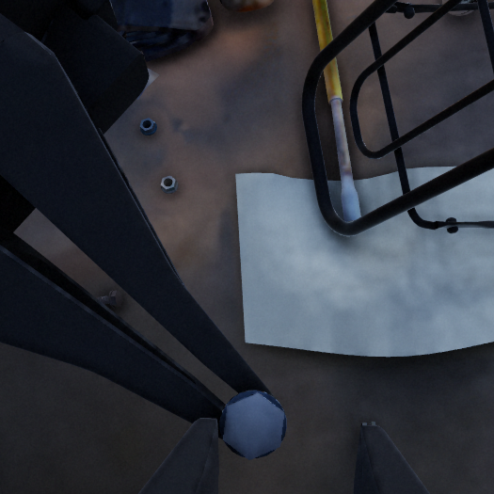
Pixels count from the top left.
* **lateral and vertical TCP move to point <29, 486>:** 7 inches left / 11 inches down
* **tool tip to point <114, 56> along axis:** 3 inches
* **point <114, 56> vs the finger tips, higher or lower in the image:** higher
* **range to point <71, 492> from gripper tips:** 15 inches
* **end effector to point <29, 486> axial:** 9 inches
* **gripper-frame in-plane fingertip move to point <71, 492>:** 6 inches left / 11 inches down
